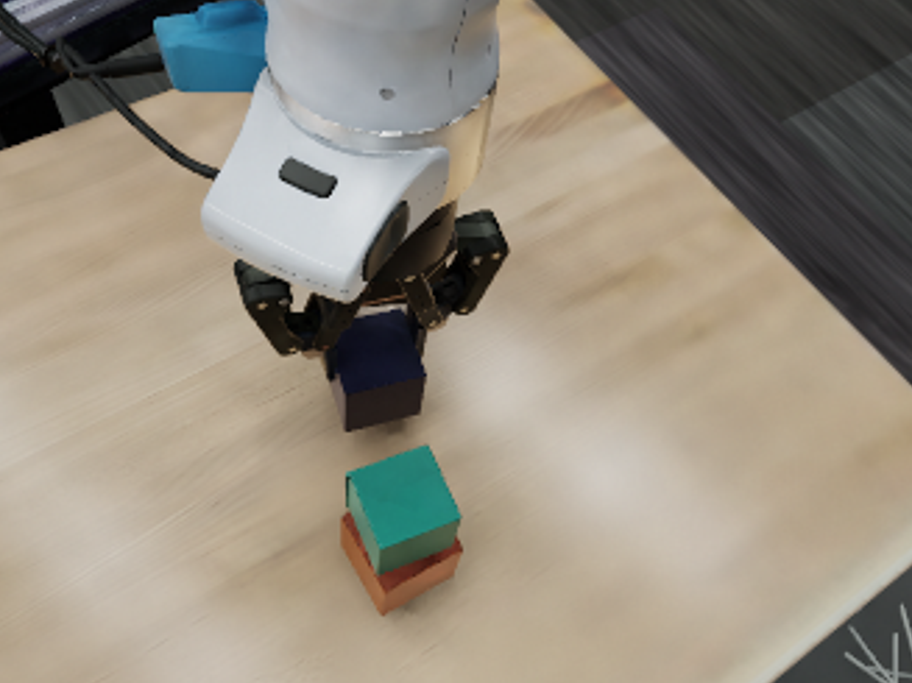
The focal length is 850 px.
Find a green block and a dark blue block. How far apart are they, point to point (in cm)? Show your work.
Green block: pixel (416, 528), depth ≈ 42.1 cm
Dark blue block: pixel (369, 363), depth ≈ 49.7 cm
Gap across the image ≈ 9.2 cm
Depth gap = 49.7 - 42.1 = 7.6 cm
Total distance = √(gap across the image² + depth gap²) = √(9.2² + 7.6²) = 11.9 cm
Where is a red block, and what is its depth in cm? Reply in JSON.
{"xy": [411, 584], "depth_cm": 46.7}
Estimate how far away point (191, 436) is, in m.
0.53
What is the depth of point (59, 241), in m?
0.58
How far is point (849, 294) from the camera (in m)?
1.95
